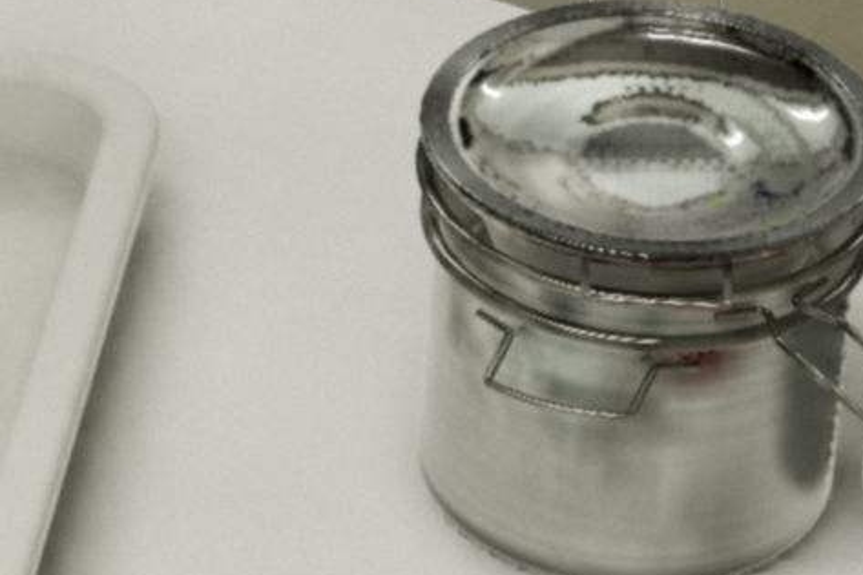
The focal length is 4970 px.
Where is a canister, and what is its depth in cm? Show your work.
Position in the image: (688, 459)
Endpoints: (423, 361), (821, 511)
Size in pixels = √((821 − 423)² + (511 − 361)²) = 425 px
Physical size ≈ 9.1 cm
Depth = focal length × physical size ÷ size in pixels = 4970 × 9.1 ÷ 425 = 106.4 cm
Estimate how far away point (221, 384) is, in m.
1.10
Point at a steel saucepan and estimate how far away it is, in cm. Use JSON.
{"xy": [464, 236], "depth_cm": 101.8}
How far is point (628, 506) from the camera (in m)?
1.04
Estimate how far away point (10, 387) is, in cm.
108.3
